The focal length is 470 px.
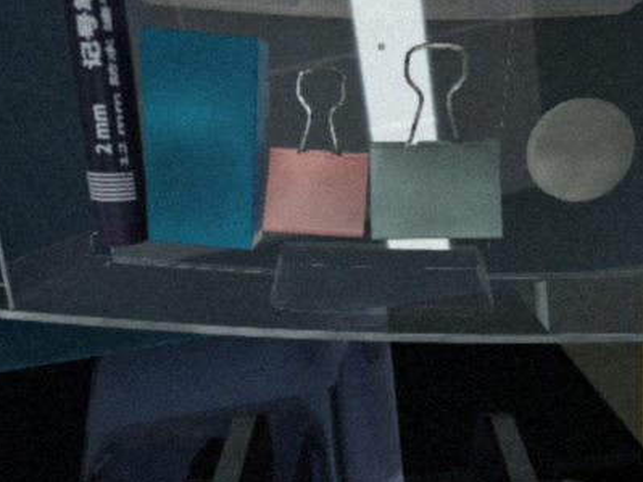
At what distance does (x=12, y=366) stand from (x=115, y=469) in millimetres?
193

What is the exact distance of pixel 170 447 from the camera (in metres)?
0.430

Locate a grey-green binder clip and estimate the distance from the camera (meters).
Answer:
(447, 189), 0.149 meters

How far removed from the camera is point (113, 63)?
143 mm

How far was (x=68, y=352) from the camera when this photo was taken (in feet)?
0.876

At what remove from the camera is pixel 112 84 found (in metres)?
0.144

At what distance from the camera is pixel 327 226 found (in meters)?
0.150

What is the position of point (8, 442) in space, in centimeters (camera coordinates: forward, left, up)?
(45.8, 28.6, -18.7)

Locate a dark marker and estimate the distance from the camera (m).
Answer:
(105, 79), 0.143 m

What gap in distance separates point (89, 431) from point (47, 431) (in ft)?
0.214

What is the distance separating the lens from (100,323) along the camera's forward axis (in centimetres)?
12.6

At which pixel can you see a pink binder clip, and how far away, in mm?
[308, 203], 152 mm

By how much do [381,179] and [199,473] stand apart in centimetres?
9.6

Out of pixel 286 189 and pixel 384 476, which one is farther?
pixel 384 476

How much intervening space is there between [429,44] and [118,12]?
89 mm

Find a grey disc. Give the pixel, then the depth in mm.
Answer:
(574, 157), 134 mm

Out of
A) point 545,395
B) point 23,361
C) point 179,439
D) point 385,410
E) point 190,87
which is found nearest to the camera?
point 190,87

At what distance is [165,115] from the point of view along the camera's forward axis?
14.4cm

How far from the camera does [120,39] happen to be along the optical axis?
144 mm

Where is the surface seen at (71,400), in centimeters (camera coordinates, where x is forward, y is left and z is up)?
(54.7, 27.4, -17.8)

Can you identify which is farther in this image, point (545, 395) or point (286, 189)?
point (545, 395)
